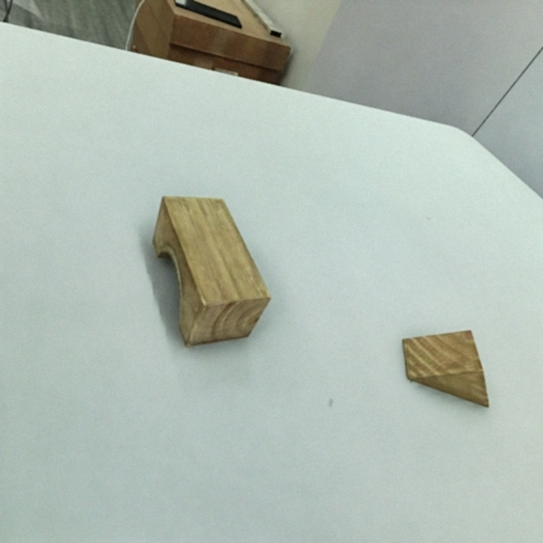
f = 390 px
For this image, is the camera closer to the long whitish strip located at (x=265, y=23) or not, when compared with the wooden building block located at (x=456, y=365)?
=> no
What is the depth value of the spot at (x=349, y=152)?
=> 35.0 cm
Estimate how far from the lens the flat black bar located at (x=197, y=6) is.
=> 93.5 cm
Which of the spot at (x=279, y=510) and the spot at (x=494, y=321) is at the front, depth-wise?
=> the spot at (x=279, y=510)
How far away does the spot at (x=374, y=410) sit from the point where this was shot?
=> 17.3 cm
